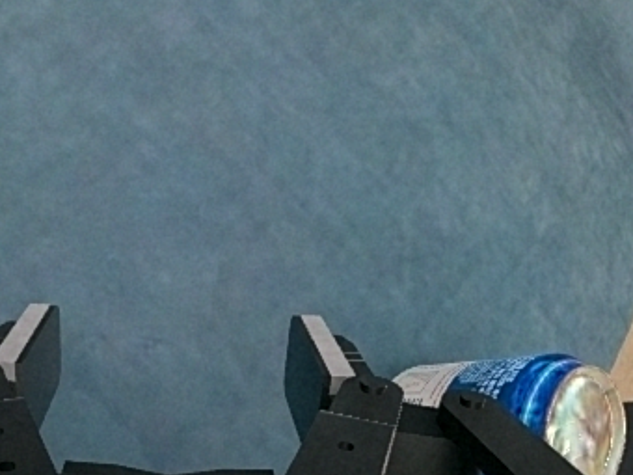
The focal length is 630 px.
Give the 3D distance separating the spot at pixel column 524, row 194 and the spot at pixel column 440, row 472. (in centimeters) Roughly is fine.
=> 31
Measure the spot at pixel column 566, row 356 to the spot at pixel column 630, row 244, straight line. (in centimeters) Roughly is fine.
=> 26
Roughly how far is the spot at pixel column 488, row 418 from the spot at pixel column 235, row 194 in the actual scene? (in centimeters) Roughly is fine.
=> 21
how far away is the spot at pixel column 501, row 71 from the camera in this shot
(in centimeters) Roughly is fine.
=> 41
